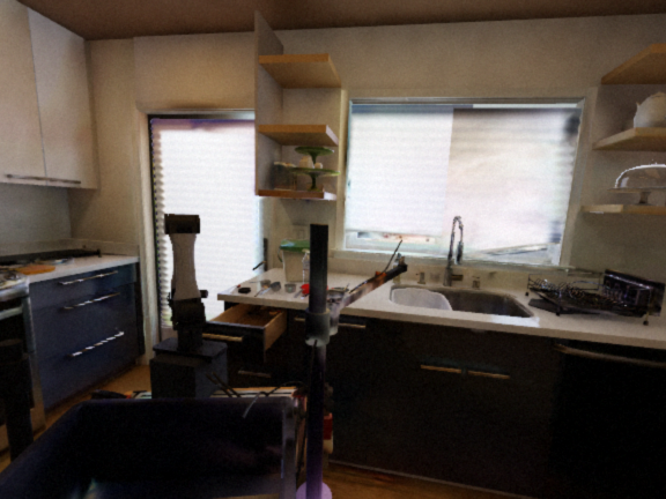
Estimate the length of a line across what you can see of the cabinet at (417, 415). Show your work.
Physical size: about 39.8 cm
Edge pixels: (370, 410), (456, 420)
Apparent size = sqrt((456 - 370)^2 + (420 - 410)^2) = 87 px
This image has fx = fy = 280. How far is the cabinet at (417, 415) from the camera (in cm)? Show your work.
Depth = focal length * physical size / apparent size = 280 * 39.8 / 87 = 128.1 cm
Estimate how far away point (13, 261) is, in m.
1.733
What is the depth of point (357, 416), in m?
1.347
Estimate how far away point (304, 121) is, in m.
1.817
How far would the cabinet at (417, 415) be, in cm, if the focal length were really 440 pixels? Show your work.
Depth = focal length * physical size / apparent size = 440 * 39.8 / 87 = 201.3 cm
